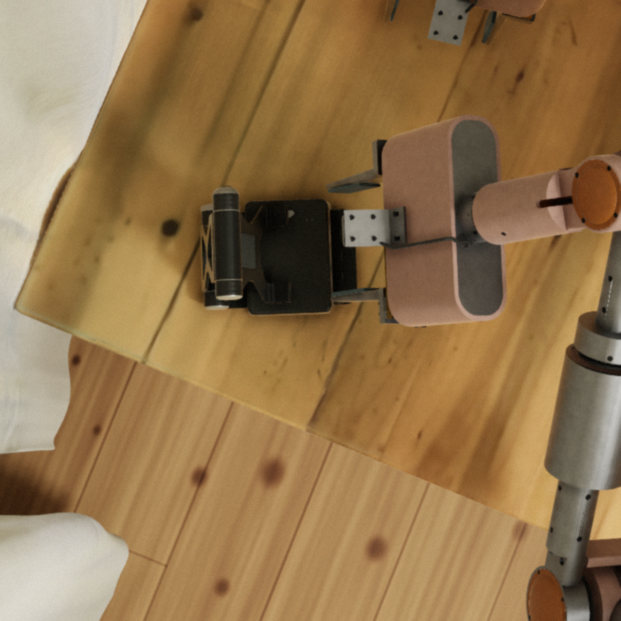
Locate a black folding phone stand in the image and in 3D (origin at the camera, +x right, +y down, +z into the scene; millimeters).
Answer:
(266, 239), at (-37, -59, 1631)

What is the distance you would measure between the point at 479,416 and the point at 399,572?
58.1 cm

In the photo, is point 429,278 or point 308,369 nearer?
point 429,278

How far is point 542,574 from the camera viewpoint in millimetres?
1421

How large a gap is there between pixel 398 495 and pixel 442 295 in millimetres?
838

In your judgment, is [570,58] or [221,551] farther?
[221,551]

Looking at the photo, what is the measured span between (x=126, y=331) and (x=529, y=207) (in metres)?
0.460

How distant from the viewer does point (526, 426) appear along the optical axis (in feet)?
5.393

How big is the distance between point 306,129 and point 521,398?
0.962 ft

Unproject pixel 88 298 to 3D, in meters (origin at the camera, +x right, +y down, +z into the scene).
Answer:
(-0.188, -0.010, 1.647)

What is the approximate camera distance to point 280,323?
5.405 feet

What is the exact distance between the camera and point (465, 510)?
219.1cm

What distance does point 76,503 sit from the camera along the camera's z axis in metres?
2.187

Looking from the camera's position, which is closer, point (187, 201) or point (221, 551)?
point (187, 201)

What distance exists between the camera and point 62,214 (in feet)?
5.420

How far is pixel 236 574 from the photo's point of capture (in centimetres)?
218.4

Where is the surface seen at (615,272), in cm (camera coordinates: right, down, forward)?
(20.6, -2.6, 131.2)

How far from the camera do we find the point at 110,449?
86.29 inches
